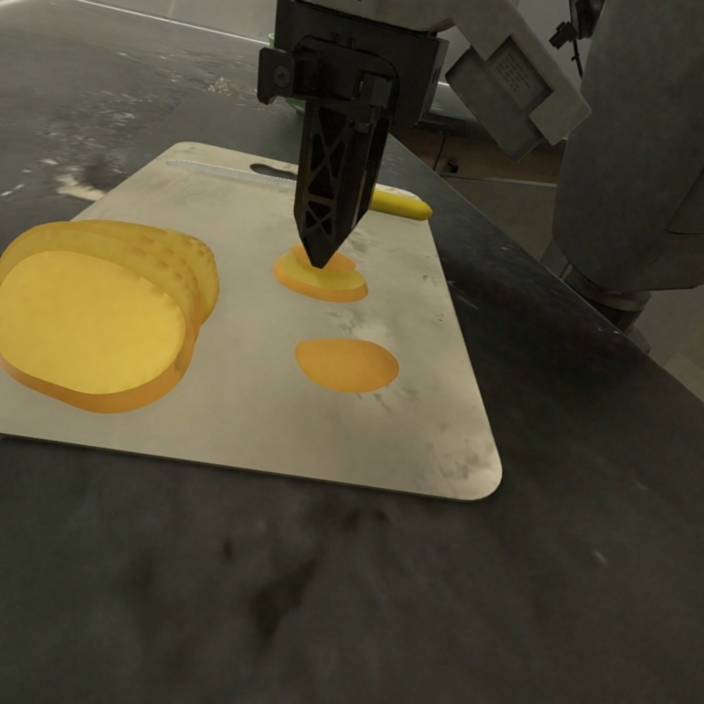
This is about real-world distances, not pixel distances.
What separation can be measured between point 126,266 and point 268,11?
4.051ft

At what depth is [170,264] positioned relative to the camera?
6.37 inches

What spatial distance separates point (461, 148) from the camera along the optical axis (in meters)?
0.878

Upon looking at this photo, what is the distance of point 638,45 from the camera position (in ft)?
1.044

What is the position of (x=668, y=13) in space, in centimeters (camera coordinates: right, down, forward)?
(21.8, -23.3, 29.3)

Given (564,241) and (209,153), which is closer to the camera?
(209,153)

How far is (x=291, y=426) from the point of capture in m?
0.148

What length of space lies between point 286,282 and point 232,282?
0.027 meters

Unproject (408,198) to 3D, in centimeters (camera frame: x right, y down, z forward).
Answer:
(4.3, -11.7, 32.3)

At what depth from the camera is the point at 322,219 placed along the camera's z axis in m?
0.191

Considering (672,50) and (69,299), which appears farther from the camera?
(672,50)

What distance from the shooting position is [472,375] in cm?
19.3

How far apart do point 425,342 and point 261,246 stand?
110mm

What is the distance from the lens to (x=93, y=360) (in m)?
0.132

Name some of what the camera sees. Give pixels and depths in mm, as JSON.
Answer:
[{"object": "yellow handled knife", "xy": [404, 210], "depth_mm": 316}, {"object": "potato slice", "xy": [64, 327], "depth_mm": 134}]

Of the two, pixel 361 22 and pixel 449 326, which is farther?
pixel 449 326

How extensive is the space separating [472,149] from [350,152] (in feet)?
2.722

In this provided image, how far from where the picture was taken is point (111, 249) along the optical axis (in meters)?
0.153
